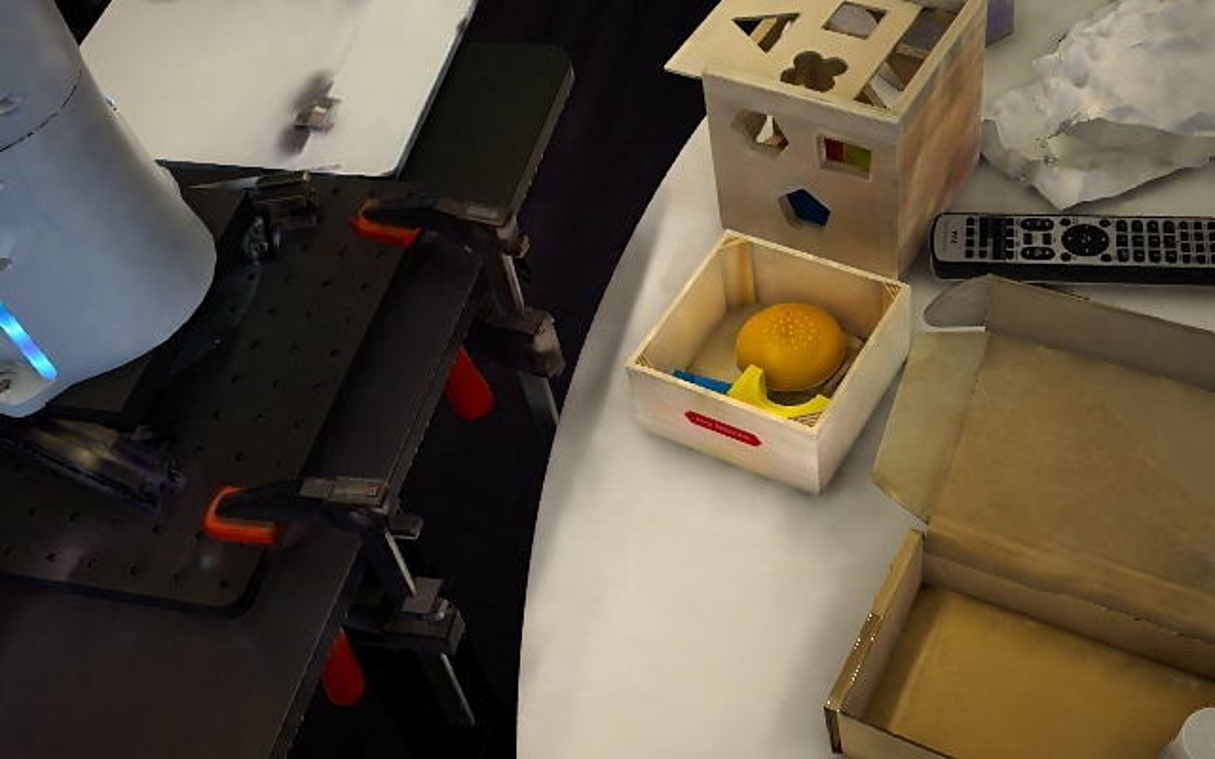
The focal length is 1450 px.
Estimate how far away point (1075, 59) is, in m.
1.023
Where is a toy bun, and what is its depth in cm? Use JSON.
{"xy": [800, 353], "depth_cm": 92.4}
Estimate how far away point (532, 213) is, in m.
2.220
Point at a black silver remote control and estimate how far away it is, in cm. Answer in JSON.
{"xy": [1077, 240], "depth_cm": 96.3}
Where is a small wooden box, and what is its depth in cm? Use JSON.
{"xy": [857, 300], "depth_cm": 93.7}
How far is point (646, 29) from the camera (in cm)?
248.0
